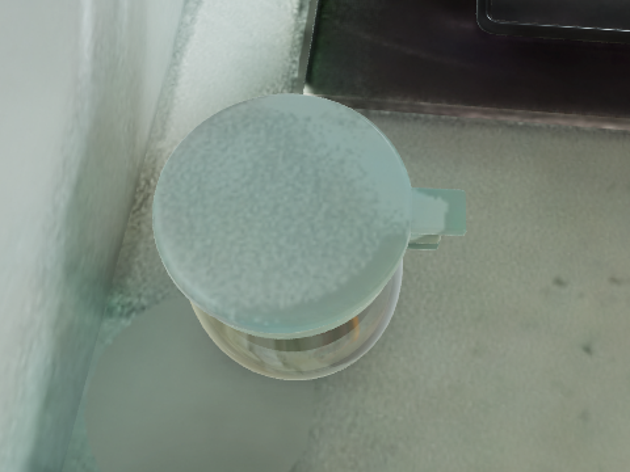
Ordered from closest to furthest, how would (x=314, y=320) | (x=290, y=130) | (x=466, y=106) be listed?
(x=314, y=320) < (x=290, y=130) < (x=466, y=106)

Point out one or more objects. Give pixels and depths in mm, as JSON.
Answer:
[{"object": "seasoning jar", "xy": [285, 182], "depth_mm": 227}]

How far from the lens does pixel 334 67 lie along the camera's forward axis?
349 mm

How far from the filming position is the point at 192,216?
0.224 m

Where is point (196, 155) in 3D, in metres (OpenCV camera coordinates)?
(-0.040, -0.027, 0.234)

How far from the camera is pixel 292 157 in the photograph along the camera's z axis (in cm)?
23.1

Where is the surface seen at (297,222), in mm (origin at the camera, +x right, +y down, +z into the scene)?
(-6, -4, 221)

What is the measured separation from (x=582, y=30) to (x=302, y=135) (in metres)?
0.187

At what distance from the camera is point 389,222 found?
22.0 cm

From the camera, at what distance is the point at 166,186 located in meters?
0.229

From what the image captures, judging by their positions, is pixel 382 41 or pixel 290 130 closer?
pixel 290 130

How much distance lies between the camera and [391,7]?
36.3 centimetres

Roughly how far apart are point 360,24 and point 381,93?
0.148ft

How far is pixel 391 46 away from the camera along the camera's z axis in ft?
1.156

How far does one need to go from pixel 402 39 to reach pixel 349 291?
0.188 meters

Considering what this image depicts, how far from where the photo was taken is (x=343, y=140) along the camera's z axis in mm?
233

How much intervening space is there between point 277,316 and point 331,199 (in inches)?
1.67

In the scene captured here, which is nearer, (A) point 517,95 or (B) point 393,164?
(B) point 393,164
